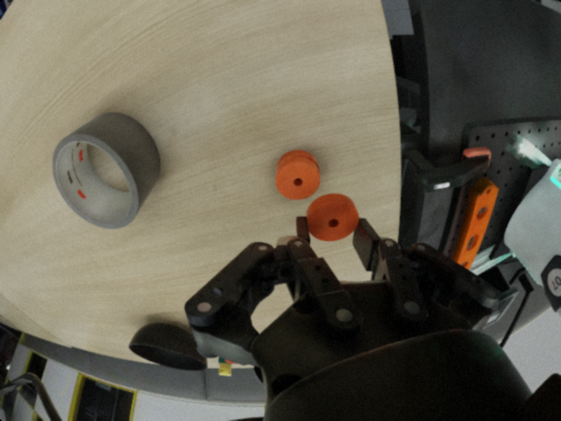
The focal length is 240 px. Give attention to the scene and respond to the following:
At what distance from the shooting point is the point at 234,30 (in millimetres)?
133

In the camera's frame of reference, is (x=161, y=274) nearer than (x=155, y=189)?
No

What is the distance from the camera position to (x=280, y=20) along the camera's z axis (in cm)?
13.0

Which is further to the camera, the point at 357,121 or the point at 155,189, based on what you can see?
the point at 155,189

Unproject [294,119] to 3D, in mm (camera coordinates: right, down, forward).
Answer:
(11, -71, 179)

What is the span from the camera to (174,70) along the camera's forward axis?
148 mm

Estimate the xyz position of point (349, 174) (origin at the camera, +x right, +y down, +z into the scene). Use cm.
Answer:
(6.3, -3.3, 21.1)

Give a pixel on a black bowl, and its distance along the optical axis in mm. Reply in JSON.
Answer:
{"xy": [178, 350], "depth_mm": 352}

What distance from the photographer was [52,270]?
12.55 inches

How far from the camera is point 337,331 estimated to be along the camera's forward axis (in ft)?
0.214

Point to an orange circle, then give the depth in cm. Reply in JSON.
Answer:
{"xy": [328, 223], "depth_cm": 16.3}

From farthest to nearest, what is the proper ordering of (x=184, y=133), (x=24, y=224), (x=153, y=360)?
(x=153, y=360) > (x=24, y=224) > (x=184, y=133)

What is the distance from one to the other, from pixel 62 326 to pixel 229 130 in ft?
3.309

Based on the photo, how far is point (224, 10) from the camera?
123mm

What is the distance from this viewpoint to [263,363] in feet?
0.199

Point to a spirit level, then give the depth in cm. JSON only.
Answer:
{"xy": [475, 233], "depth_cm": 24.5}

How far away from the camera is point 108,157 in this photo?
188 millimetres

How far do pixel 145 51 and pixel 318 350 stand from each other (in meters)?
0.211

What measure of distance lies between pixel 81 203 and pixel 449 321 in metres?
0.275

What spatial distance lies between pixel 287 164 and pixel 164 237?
0.567ft
